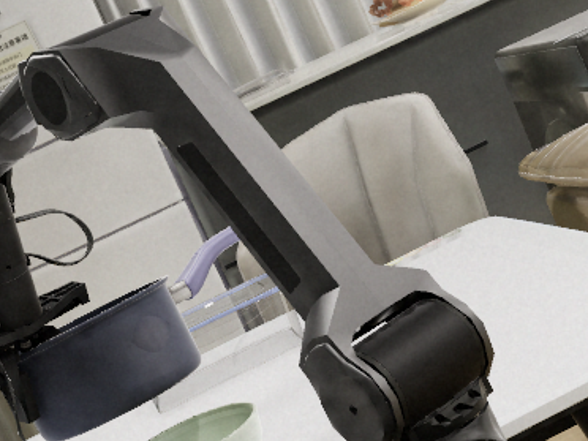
### Compute the depth of the dark blue saucepan near [101, 362] in camera coordinates. Use cm. Just the number.
115.5

### Compute the depth of point [400, 149] in camera coordinates. Use cm. Just the number.
244.8

### Compute the depth of point [353, 310] in camera coordinates. Use cm. Just the number.
81.0

